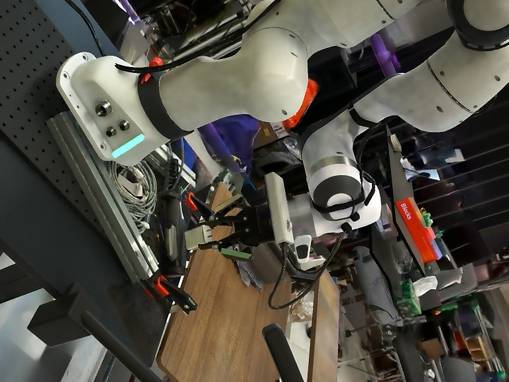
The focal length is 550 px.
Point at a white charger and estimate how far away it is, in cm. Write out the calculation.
Position in the image: (195, 235)
Endpoints: (185, 242), (210, 232)
Apparent size = √((210 - 185)² + (242 - 232)²) = 27 px
Physical size ≈ 5.4 cm
Distance from the camera = focal length × physical size / apparent size = 550 × 5.4 / 27 = 110.0 cm
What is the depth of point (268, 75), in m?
0.787
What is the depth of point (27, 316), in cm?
170.3
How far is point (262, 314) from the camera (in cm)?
153.0
